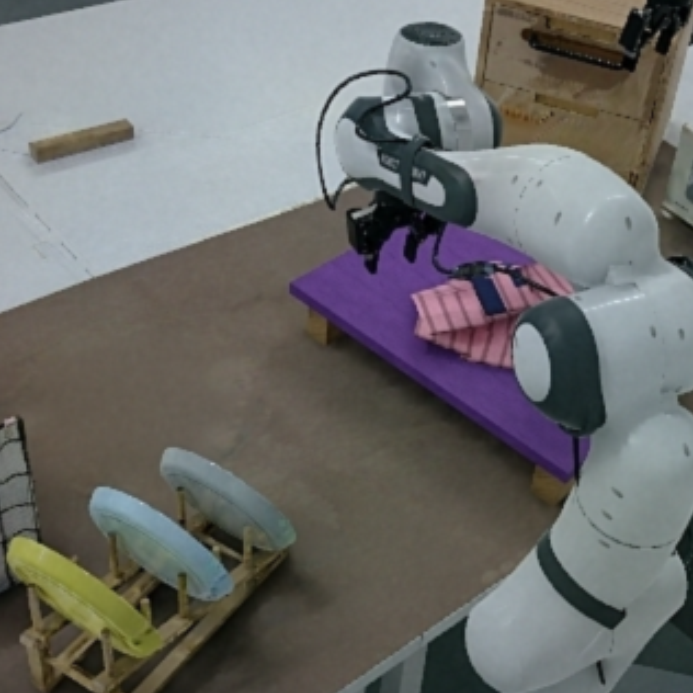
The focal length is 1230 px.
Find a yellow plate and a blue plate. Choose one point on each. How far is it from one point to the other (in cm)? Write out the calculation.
Yellow plate: pixel (93, 610), depth ≈ 118.4 cm
Blue plate: pixel (139, 527), depth ≈ 127.4 cm
Difference across the image ≈ 6.7 cm
Depth difference = 127.4 - 118.4 = 9.0 cm
Total distance = sqrt(difference across the image^2 + depth difference^2) = sqrt(6.7^2 + 9.0^2) = 11.2 cm
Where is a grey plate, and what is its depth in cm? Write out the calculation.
Pixel: (235, 496)
Opposite edges: (162, 458), (290, 543)
Span in the image = sqrt((290 - 162)^2 + (543 - 458)^2) = 154 px
True span ≈ 17.7 cm
Distance = focal length * true span / span in the image = 1230 * 17.7 / 154 = 141.4 cm
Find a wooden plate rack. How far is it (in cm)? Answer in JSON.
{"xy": [110, 683], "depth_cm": 125.4}
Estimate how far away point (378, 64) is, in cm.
250.9
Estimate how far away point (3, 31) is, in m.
2.397
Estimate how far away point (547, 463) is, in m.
1.590
